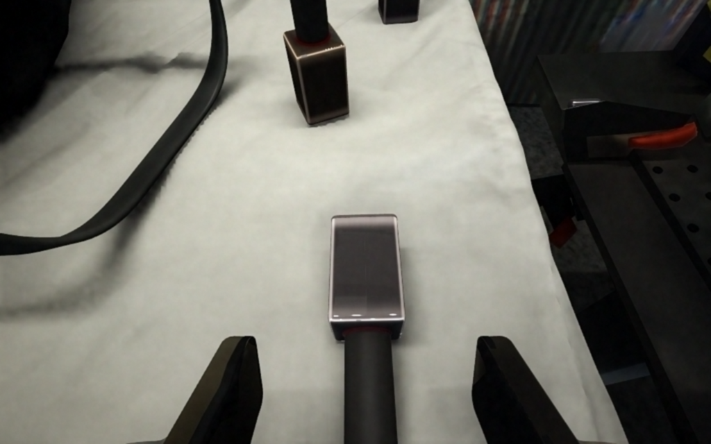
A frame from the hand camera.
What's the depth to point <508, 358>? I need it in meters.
0.075 meters
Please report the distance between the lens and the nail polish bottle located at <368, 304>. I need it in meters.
0.120 meters
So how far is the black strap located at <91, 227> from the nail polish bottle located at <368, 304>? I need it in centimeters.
12.5 centimeters
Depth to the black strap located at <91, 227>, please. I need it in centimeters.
15.1 centimeters
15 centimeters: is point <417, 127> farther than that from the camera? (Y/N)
Y
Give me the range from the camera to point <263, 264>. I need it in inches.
6.3 inches
